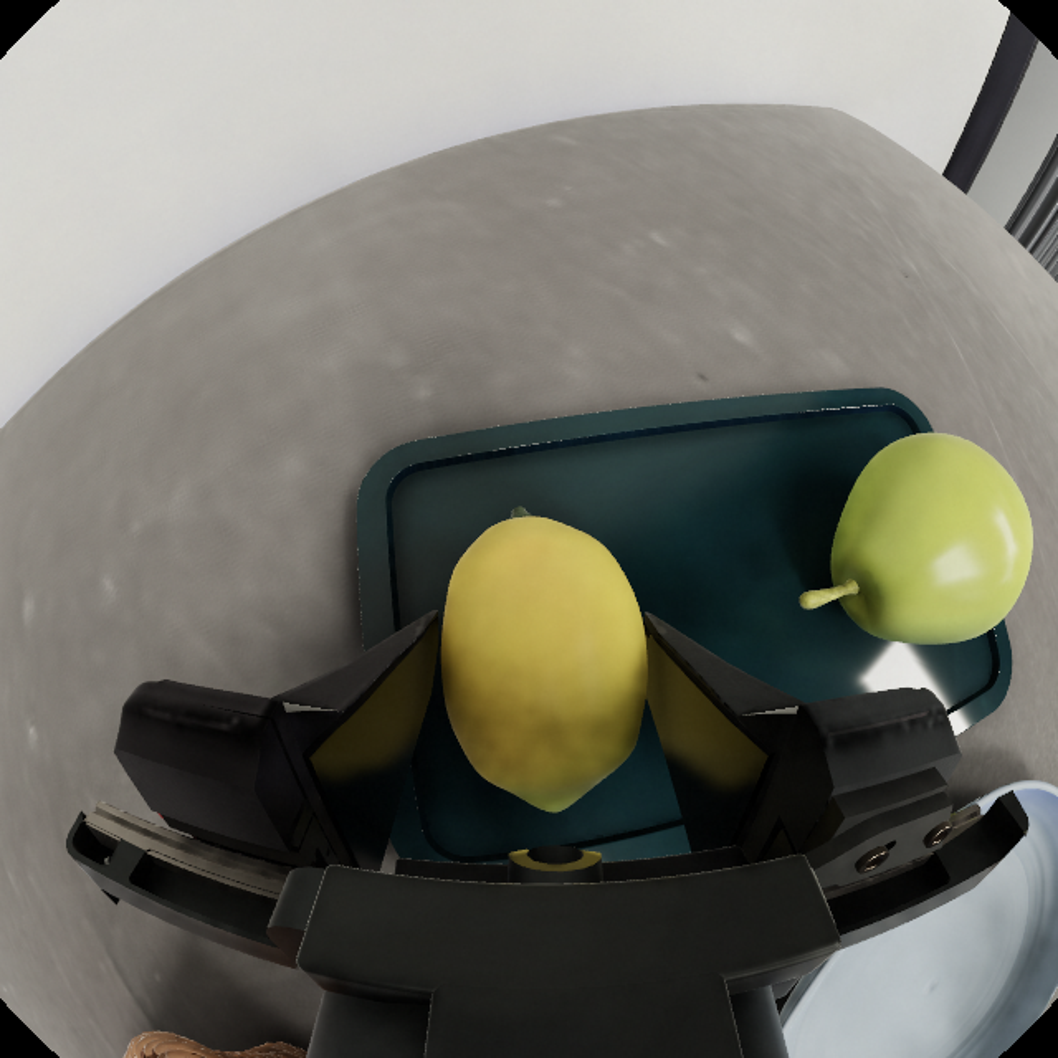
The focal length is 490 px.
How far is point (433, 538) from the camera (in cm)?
17.1
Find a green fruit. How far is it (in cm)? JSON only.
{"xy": [915, 543], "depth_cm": 10.7}
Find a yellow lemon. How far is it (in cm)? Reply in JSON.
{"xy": [523, 683], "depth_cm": 9.9}
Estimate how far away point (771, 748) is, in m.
0.066
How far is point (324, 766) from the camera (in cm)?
6.8
